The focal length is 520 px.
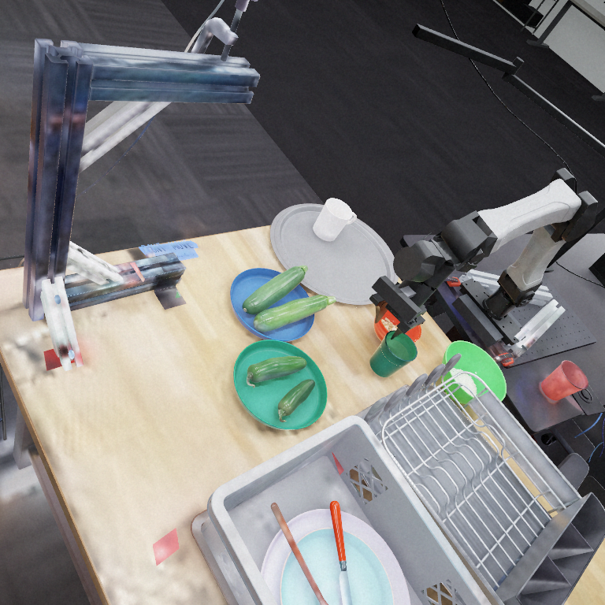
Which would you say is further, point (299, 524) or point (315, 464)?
point (315, 464)

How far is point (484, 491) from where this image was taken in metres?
0.977

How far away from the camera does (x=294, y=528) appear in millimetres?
798

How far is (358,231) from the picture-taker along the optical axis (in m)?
1.389

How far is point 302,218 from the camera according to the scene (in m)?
1.318

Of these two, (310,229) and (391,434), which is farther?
(310,229)

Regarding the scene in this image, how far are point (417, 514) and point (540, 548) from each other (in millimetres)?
235

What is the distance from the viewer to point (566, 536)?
871 millimetres

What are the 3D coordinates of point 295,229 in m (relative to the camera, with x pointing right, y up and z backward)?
(-0.018, 0.179, -1.278)

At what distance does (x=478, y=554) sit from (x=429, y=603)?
12.5 cm

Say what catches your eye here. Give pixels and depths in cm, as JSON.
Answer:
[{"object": "knife", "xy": [343, 573], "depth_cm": 77.3}, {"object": "grey dish rack", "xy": [499, 506], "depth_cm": 94.7}, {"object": "white mug", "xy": [326, 231], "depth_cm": 127.6}, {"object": "red cup", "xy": [566, 382], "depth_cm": 122.9}, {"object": "green cup", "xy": [392, 355], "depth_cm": 103.0}, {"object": "large green zucchini", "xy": [317, 302], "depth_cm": 107.4}]

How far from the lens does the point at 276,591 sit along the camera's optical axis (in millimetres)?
736

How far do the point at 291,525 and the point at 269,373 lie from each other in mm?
257

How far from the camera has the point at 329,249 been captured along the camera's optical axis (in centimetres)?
128.9

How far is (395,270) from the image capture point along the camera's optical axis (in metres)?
0.901

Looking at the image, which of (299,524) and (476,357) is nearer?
(299,524)

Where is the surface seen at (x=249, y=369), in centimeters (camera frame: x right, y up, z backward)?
(-9.5, -11.8, -92.6)

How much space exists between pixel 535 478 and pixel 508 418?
0.407 feet
